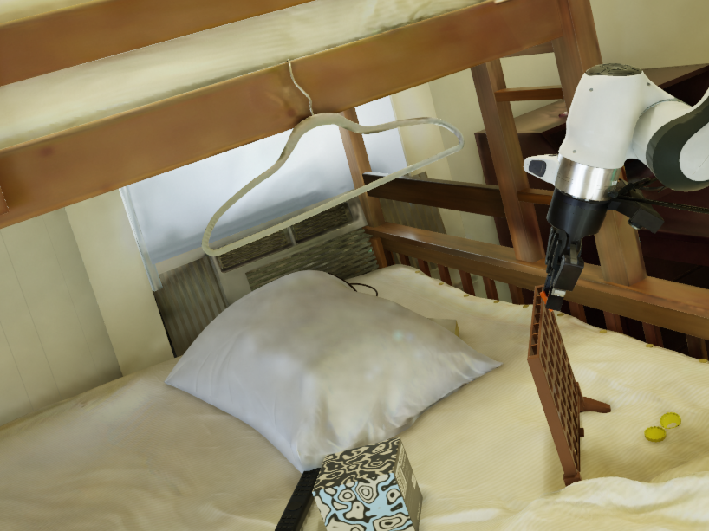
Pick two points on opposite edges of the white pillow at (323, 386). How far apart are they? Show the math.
True size ≈ 38.6 cm
Endpoints: (280, 452), (382, 298)
Size in pixels = √((382 - 280)² + (452 - 298)²) = 185 px
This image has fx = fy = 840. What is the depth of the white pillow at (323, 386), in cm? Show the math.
Depth = focal length · true size / size in pixels = 840 · 38.6 / 185 = 175.3 cm
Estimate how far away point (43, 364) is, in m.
2.23
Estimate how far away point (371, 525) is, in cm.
123.8
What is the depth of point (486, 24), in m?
1.44
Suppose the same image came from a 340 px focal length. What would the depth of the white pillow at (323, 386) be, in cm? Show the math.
Depth = focal length · true size / size in pixels = 340 · 38.6 / 185 = 70.9 cm
